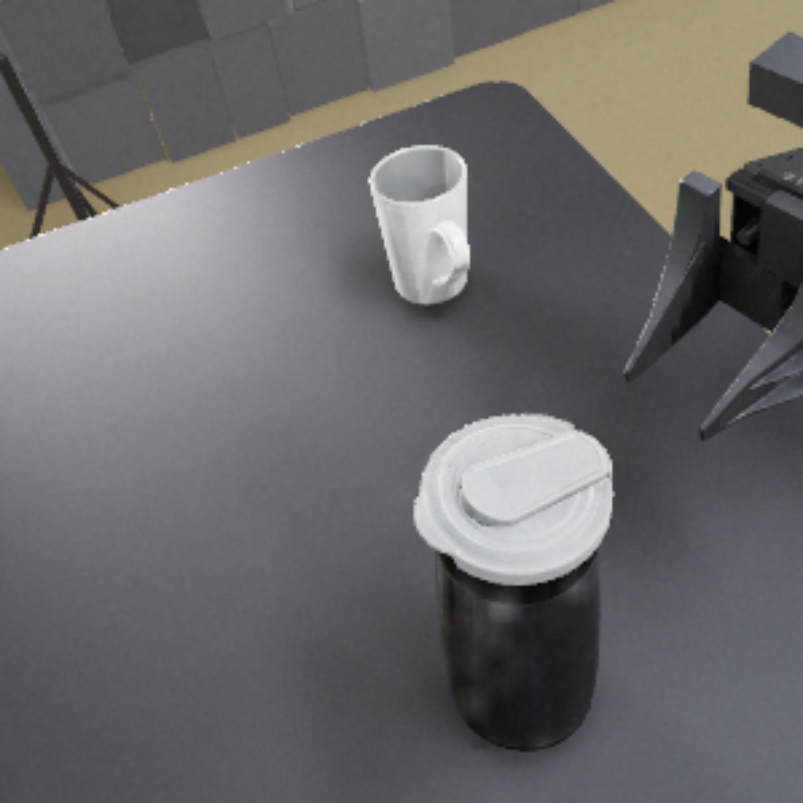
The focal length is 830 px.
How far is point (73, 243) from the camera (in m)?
0.962
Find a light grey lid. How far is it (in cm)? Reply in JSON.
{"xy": [530, 519], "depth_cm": 36.6}
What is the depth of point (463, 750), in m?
0.537
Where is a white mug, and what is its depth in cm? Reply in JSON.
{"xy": [420, 259], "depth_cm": 74.6}
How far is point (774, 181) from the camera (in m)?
0.420
